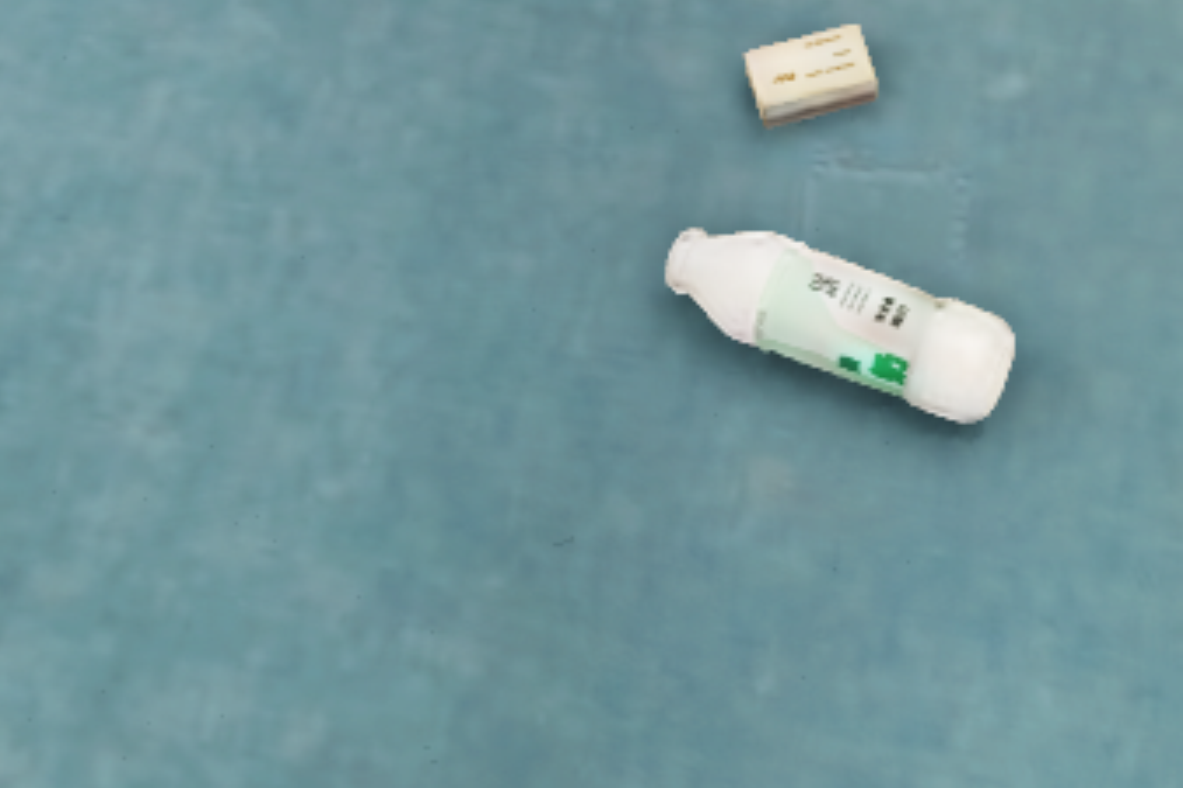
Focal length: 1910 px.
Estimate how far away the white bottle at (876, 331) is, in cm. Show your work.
Actual size ≈ 11.9 cm
Edges: (672, 254), (1003, 379)
Size in pixels = √((1003 − 672)² + (379 − 254)²) = 354 px
Distance from the camera = focal length × actual size ÷ size in pixels = 1910 × 11.9 ÷ 354 = 64.2 cm
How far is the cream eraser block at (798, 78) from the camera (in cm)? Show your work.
Actual size ≈ 4.4 cm
Edges: (752, 90), (870, 61)
Size in pixels = √((870 − 752)² + (90 − 61)²) = 122 px
Distance from the camera = focal length × actual size ÷ size in pixels = 1910 × 4.4 ÷ 122 = 68.9 cm
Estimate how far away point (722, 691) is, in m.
0.604
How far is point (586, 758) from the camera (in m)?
0.597
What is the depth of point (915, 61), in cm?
70.8
